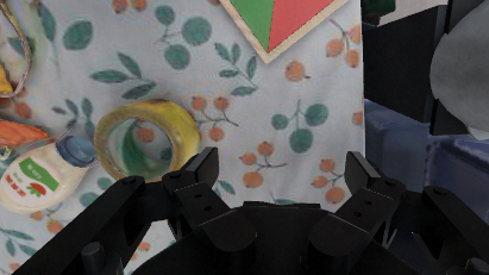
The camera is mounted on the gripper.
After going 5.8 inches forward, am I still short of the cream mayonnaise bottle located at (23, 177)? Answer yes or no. No.
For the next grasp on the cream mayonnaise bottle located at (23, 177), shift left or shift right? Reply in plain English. It's left for the cream mayonnaise bottle located at (23, 177).
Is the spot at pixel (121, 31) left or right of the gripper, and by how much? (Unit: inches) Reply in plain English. About 7.5 inches left, I think.
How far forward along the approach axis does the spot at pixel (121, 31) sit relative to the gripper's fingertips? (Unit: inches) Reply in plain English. I'd say 5.5 inches.
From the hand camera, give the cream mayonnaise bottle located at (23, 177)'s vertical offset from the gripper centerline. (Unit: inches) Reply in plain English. Estimate: 2.9 inches down.
